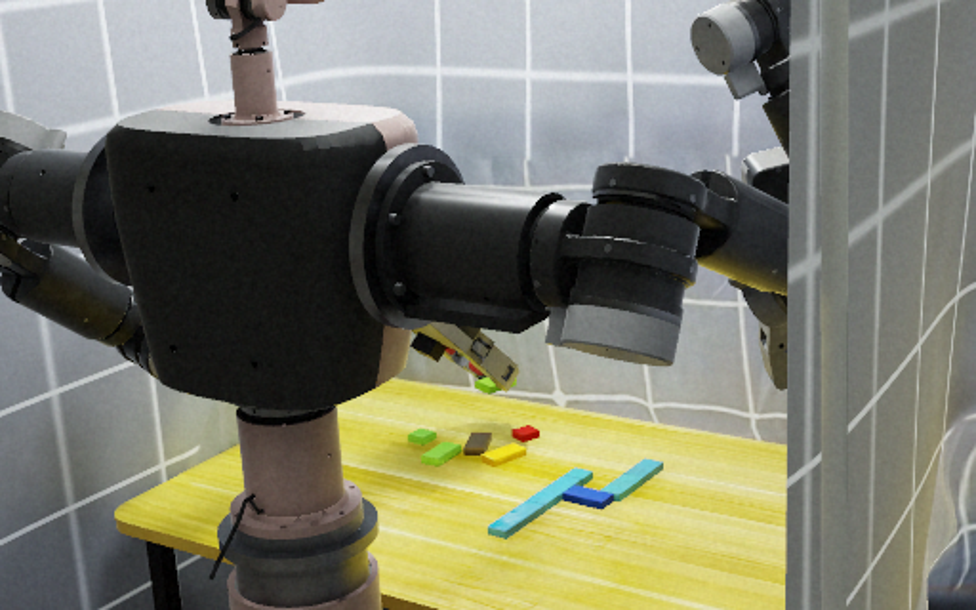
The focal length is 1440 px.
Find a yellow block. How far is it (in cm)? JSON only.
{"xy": [504, 458], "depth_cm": 197.9}
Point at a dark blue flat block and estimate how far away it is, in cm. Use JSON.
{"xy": [601, 498], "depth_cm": 183.2}
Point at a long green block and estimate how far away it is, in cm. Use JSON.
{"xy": [450, 448], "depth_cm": 201.3}
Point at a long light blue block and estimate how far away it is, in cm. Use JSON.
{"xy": [519, 513], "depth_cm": 180.2}
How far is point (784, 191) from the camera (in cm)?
142.9
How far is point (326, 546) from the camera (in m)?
1.429
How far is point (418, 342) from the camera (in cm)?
195.0
